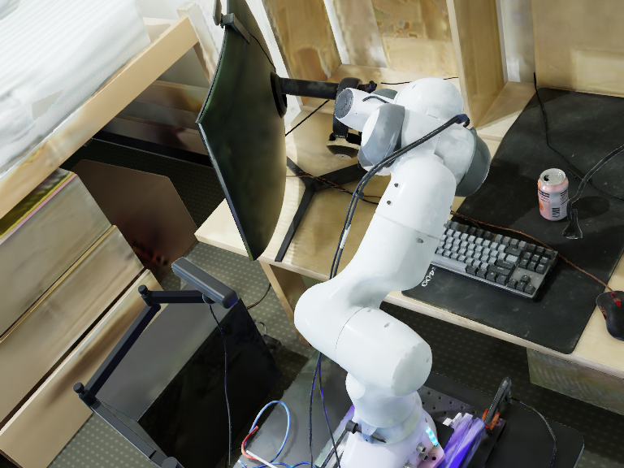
How far away from the viewer does the pink can seen at [554, 179] sit? Use m. Tell me briefly.
=> 1.54 m, roughly.
Checking: how far is the black monitor seen at [245, 79] from my camera right now? Use m. Tell me briefly.
=> Approximately 1.52 m.
Looking at this photo, is the surface at [23, 43] or the surface at [600, 329] farther from where the picture was taken? Answer in a sentence.
=> The surface at [23, 43] is the farther one.
Of the surface at [507, 136] and the surface at [147, 58], which has the smaller depth? Answer in a sentence.
=> Pretty sure it's the surface at [507, 136].
